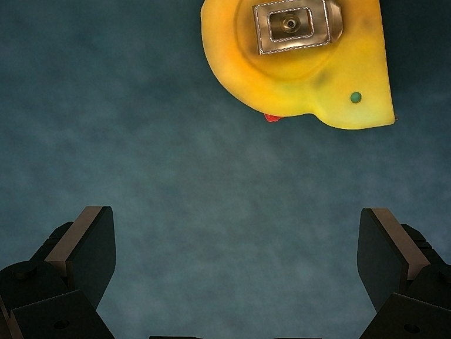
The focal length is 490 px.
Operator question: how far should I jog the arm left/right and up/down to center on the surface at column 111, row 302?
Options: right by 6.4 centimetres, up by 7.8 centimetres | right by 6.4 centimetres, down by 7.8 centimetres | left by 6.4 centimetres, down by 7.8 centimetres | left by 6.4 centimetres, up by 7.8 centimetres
left by 6.4 centimetres, down by 7.8 centimetres
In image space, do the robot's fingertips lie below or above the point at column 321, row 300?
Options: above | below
above
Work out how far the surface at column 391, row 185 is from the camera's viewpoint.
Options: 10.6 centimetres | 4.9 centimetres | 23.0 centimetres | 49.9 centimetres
23.0 centimetres
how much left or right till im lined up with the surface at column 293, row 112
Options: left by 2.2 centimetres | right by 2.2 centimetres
right by 2.2 centimetres
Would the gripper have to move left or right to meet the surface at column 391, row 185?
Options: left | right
right
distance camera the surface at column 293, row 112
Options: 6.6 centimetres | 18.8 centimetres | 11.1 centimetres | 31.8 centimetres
18.8 centimetres
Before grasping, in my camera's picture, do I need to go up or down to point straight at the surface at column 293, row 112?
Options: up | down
up
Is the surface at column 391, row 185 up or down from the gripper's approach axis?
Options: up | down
down
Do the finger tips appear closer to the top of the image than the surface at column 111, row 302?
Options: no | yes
yes
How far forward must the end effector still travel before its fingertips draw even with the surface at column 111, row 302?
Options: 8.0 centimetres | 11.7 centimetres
8.0 centimetres
